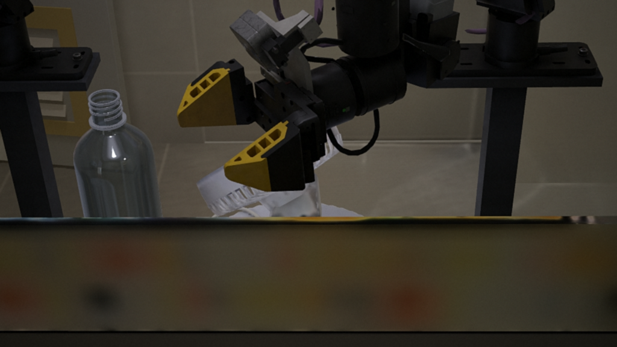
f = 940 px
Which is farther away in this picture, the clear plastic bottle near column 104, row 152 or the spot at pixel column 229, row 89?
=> The spot at pixel column 229, row 89
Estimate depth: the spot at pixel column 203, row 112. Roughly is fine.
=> 87 centimetres
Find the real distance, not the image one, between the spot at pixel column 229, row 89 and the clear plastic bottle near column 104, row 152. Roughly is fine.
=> 16 centimetres
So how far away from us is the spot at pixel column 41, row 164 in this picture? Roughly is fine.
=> 122 centimetres
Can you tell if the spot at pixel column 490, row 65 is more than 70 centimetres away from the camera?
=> Yes
